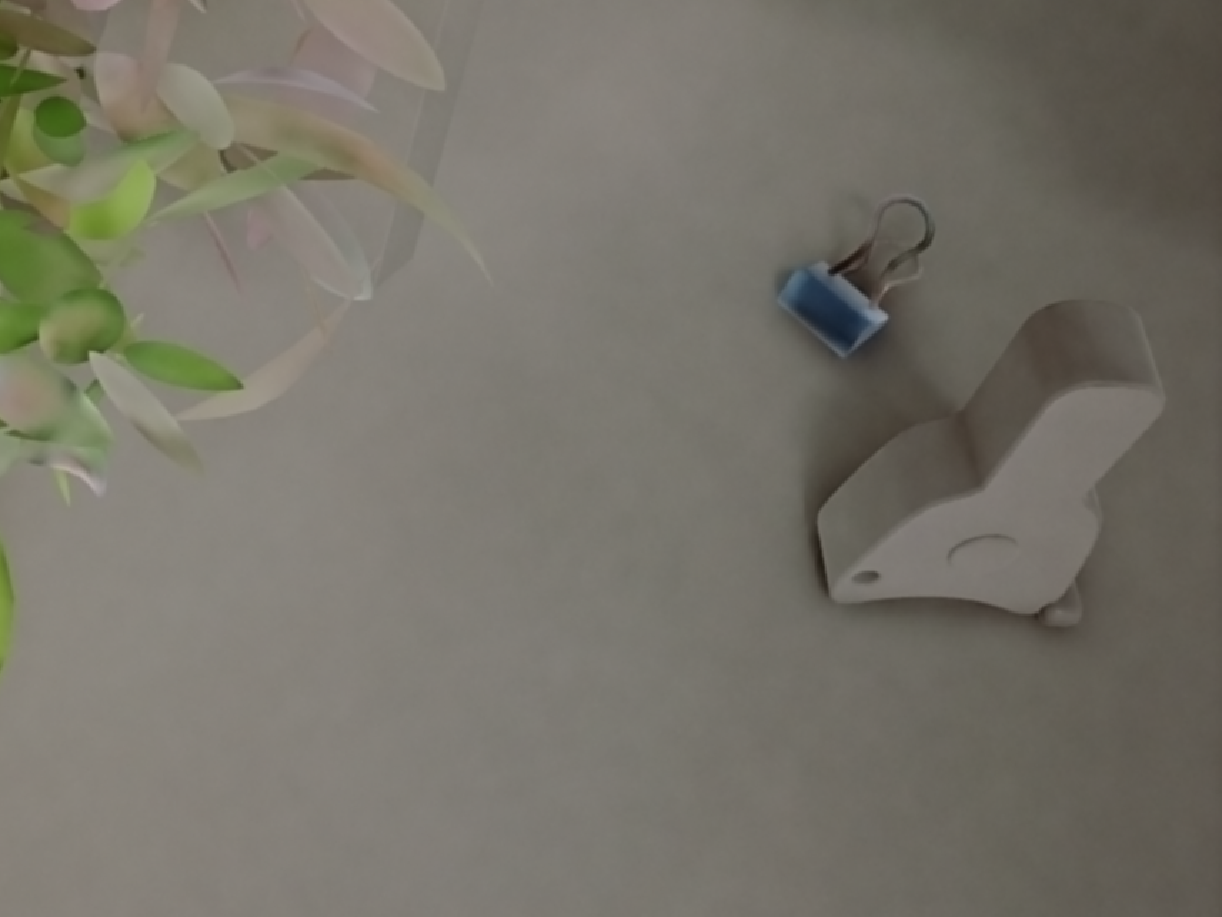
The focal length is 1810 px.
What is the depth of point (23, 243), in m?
0.26
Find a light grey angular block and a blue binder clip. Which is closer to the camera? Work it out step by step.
Light grey angular block: at (972, 530), depth ≈ 37.4 cm
Blue binder clip: at (828, 316), depth ≈ 43.5 cm
Depths: 37.4 < 43.5
Answer: light grey angular block
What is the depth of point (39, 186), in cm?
25.9
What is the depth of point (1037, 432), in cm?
34.4
